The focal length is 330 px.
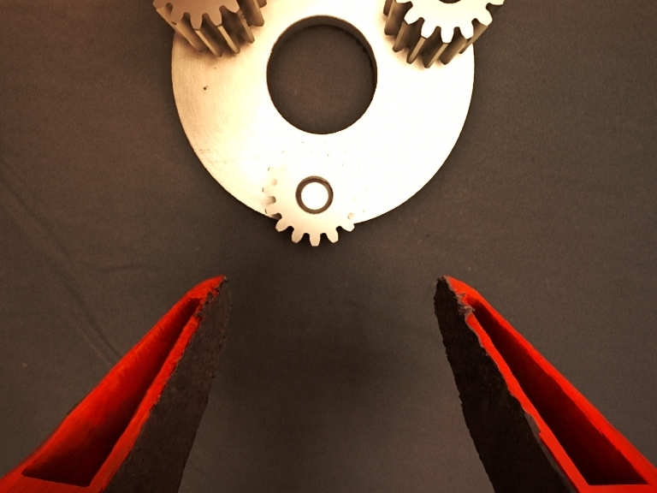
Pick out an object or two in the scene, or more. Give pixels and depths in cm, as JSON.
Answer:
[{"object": "gear", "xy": [340, 209], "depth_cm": 13.3}]

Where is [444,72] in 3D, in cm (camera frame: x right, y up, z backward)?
(5.2, 7.9, -14.8)

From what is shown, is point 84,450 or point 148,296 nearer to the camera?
point 84,450

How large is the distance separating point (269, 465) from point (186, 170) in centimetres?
17.0

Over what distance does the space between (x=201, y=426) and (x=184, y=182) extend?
13.6 cm

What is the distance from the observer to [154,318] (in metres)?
0.176

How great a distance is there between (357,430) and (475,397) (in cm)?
13.7

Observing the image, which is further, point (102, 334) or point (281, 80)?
point (102, 334)

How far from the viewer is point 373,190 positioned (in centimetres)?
15.7

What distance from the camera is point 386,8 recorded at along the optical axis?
0.460 feet

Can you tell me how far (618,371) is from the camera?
178 mm

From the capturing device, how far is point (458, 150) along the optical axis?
0.529ft

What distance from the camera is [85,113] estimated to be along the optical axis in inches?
6.31

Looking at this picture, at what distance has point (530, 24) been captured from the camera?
15.2 centimetres

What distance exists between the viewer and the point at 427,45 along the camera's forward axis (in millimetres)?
138

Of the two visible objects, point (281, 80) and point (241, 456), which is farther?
point (241, 456)

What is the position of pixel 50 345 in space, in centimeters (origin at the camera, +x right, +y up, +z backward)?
(-15.2, -5.4, -18.0)

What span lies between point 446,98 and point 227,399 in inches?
7.55
